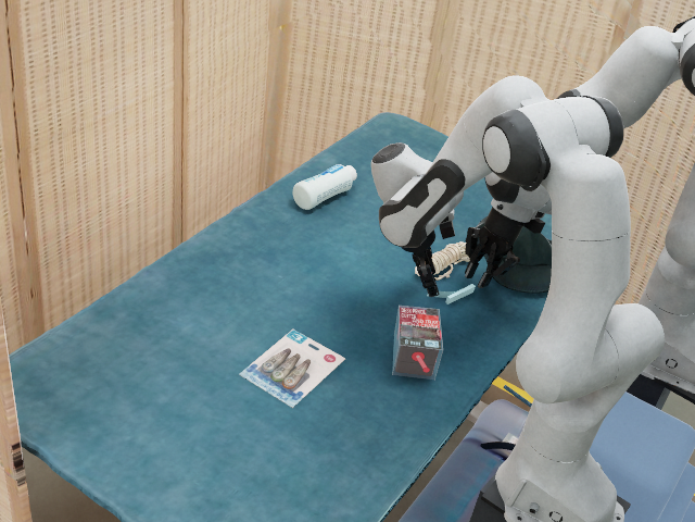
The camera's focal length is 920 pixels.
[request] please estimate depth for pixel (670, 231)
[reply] Around 1.66 m.
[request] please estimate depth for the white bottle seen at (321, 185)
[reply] Around 2.15 m.
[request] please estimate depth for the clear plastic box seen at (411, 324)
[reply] Around 1.77 m.
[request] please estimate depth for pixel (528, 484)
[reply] Around 1.51 m.
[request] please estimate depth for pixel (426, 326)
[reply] Around 1.77 m.
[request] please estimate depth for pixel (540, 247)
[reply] Around 2.06 m.
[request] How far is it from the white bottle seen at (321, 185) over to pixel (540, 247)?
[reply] It's about 0.52 m.
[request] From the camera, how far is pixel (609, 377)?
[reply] It's 1.35 m away.
